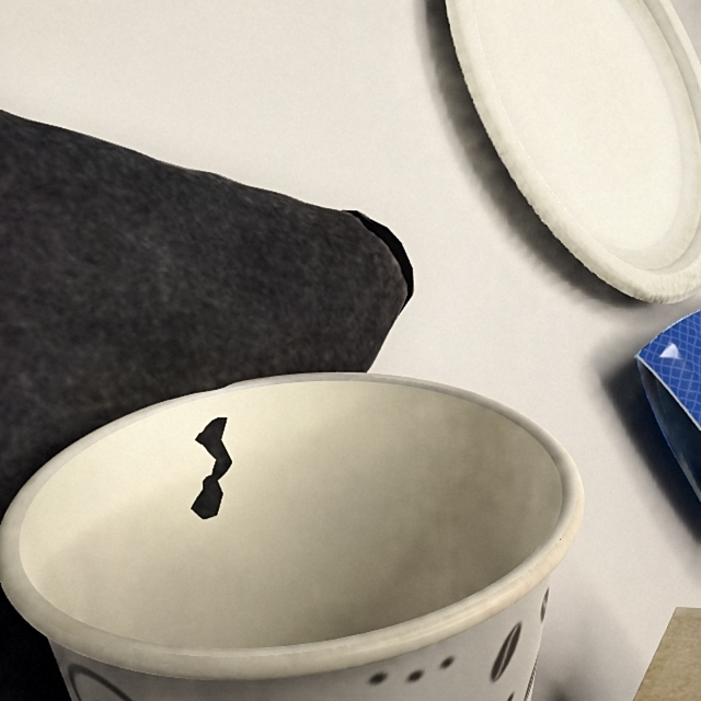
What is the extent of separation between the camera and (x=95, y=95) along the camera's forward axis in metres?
0.194

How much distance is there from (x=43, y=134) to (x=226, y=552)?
0.318ft

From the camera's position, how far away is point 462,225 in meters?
0.274

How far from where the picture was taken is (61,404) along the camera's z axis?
138 mm

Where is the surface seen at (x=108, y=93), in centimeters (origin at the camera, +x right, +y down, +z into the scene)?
(-6.6, -7.0, 19.7)

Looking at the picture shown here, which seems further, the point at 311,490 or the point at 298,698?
the point at 311,490

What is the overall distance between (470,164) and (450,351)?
0.081 metres

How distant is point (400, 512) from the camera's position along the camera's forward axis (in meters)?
0.157

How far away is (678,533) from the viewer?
0.315m

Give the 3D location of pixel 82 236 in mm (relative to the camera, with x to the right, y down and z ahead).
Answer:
(-54, -23, 146)

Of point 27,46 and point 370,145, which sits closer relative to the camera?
point 27,46

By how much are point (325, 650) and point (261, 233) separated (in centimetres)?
11.1

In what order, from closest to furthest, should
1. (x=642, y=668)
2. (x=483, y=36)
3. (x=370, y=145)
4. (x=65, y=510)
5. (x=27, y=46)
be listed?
(x=65, y=510), (x=27, y=46), (x=370, y=145), (x=642, y=668), (x=483, y=36)

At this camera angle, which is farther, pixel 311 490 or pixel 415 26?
pixel 415 26

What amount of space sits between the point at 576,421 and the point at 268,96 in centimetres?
17.1

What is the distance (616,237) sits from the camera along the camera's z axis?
33.3cm

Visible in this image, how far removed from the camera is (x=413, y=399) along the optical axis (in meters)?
0.150

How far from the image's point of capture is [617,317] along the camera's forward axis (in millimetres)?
325

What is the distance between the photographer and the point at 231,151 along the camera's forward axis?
0.217 meters

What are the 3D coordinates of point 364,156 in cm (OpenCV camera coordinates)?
(0.5, -6.8, 25.1)

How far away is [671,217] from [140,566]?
329mm

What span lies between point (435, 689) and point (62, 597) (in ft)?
0.217

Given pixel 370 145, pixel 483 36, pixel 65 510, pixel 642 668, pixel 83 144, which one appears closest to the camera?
pixel 65 510
